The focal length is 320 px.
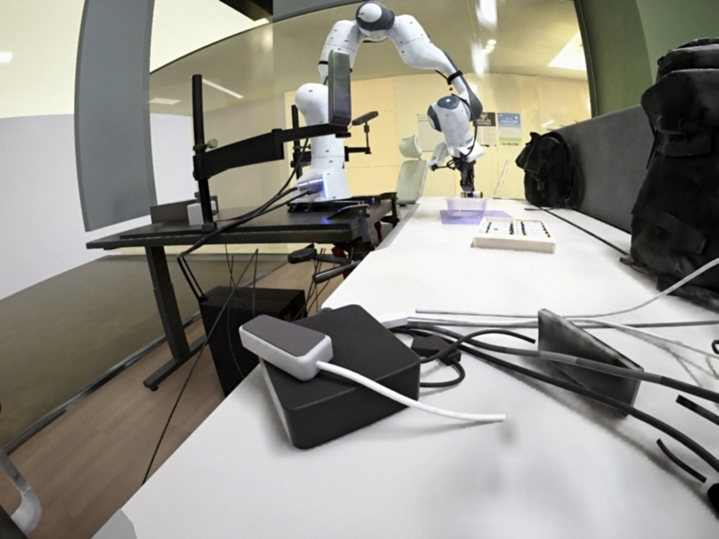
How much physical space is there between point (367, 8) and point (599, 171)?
39.35 inches

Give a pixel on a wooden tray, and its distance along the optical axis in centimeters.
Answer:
(523, 242), 61.2 centimeters

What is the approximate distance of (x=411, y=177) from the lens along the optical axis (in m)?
2.482

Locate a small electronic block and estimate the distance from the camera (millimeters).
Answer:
[274, 341], 219 millimeters

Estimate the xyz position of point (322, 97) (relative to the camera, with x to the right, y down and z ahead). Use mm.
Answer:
(-111, -520, 876)

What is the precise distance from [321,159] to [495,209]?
2.465 ft

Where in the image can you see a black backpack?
(544, 155)

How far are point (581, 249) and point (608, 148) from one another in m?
0.589

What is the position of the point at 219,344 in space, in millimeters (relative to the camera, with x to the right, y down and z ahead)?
(-529, 284, 1120)

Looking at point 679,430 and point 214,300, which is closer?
point 679,430

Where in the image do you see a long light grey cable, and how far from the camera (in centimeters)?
(646, 302), 26.1 centimeters

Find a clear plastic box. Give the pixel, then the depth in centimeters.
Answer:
(468,207), 102.7 centimeters

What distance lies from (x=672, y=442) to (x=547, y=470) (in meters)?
0.111

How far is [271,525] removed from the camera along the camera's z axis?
0.438ft

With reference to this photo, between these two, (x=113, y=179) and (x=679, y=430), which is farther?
(x=113, y=179)

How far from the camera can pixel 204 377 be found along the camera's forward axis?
141.4 cm

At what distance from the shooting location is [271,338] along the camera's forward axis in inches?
8.83

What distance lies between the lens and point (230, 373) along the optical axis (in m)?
1.155

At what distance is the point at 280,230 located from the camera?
0.771 metres

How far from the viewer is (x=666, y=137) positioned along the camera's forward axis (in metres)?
0.390

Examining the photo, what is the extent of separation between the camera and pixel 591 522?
10.4 cm

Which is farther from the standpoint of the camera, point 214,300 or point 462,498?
point 214,300
